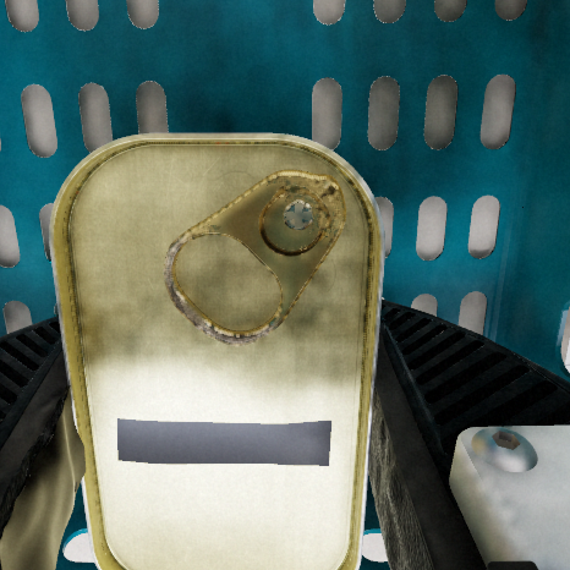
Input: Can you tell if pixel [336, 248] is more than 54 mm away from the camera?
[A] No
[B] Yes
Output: B
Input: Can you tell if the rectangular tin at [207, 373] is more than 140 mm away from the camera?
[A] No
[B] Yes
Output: A
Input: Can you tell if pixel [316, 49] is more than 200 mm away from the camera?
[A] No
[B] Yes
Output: A
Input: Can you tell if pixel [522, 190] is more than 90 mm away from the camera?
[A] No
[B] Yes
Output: B
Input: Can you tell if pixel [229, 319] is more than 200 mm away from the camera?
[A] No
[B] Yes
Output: A
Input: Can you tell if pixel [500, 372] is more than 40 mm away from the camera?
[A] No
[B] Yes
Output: B
